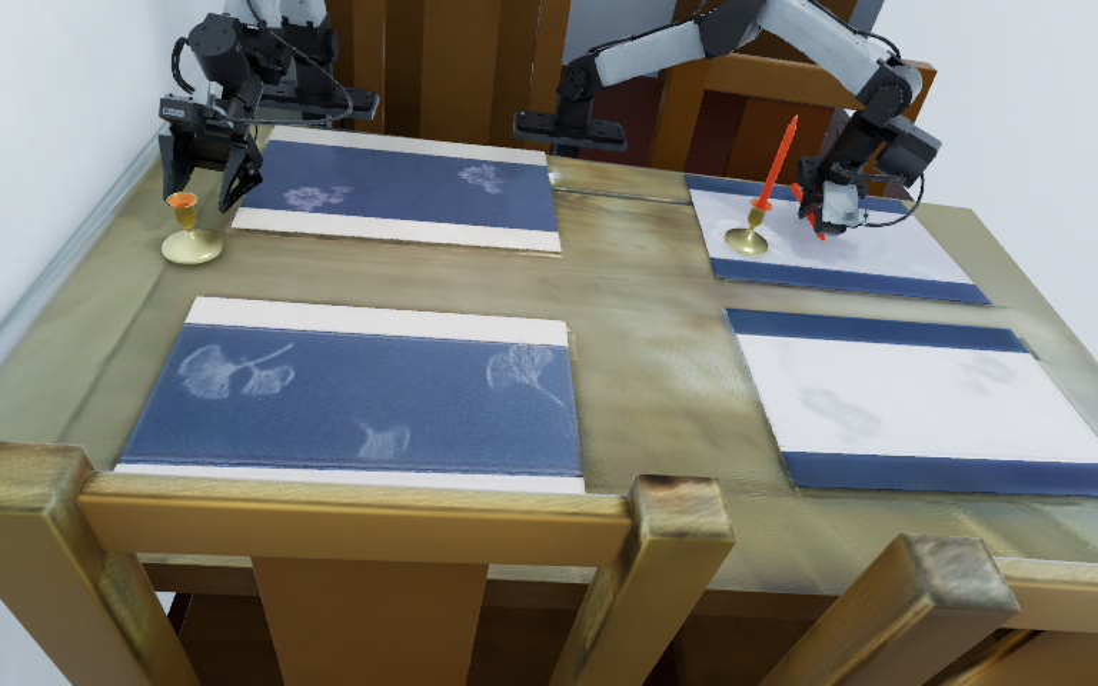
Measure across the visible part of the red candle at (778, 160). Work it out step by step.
Physical span ≈ 14.5 cm
Endpoints: (759, 208), (797, 114)
Apparent span = √((797 − 759)² + (208 − 114)²) = 101 px
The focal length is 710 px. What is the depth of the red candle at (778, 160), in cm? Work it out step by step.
Distance = focal length × physical span ÷ apparent span = 710 × 14.5 ÷ 101 = 101.9 cm
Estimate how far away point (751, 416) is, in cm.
84.0
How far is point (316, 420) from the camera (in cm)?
73.3
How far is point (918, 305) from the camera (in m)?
1.069
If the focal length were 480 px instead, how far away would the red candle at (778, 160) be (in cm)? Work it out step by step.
Distance = focal length × physical span ÷ apparent span = 480 × 14.5 ÷ 101 = 68.9 cm
